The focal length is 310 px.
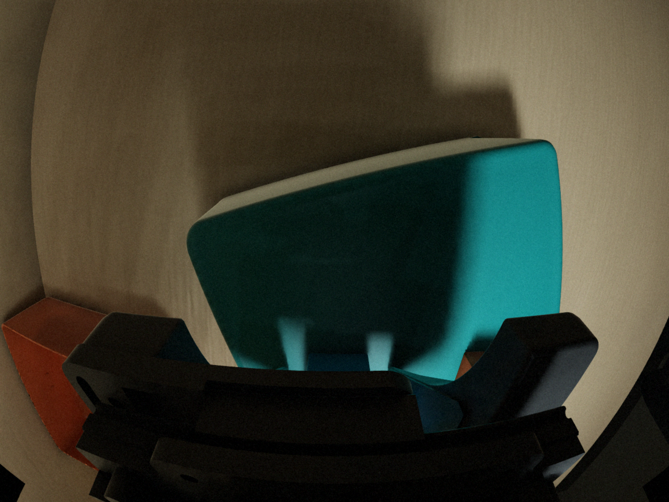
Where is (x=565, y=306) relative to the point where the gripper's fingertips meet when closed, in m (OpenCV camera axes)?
(0.204, -0.015, 0.067)

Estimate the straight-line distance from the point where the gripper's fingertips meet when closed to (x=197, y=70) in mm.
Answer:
207

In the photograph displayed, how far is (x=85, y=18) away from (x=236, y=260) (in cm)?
25.5

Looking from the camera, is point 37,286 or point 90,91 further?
point 37,286

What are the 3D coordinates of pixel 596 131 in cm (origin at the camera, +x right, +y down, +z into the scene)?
(21.0, -9.6, 17.6)

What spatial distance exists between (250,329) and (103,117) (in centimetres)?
19.5

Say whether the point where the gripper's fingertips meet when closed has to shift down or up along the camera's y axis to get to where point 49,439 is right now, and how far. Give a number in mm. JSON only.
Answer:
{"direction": "down", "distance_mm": 149}

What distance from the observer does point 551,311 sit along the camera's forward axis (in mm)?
145

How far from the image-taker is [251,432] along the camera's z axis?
33mm

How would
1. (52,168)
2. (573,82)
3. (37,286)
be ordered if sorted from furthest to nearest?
(37,286), (52,168), (573,82)

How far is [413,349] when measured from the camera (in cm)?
15.1

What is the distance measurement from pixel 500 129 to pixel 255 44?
172mm

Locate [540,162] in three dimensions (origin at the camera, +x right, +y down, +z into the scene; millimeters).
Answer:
(97, -42, 121)

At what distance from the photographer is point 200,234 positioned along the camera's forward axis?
13.2 centimetres

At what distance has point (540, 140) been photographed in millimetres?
120

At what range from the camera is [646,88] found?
0.16 m

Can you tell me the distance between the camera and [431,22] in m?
0.16

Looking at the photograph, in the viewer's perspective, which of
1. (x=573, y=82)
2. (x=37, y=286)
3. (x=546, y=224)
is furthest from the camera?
(x=37, y=286)

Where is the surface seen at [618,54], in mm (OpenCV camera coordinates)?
(249, -172, 152)

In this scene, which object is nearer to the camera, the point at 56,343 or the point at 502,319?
the point at 502,319

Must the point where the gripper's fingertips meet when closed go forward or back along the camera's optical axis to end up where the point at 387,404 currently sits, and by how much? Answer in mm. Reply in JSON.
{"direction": "back", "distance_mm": 118}

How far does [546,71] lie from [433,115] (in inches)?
4.10

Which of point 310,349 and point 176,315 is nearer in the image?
point 310,349

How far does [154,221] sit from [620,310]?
1.438ft

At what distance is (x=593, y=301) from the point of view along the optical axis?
22.1 centimetres

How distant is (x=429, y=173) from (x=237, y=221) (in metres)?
0.08

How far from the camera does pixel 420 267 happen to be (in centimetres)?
13.7
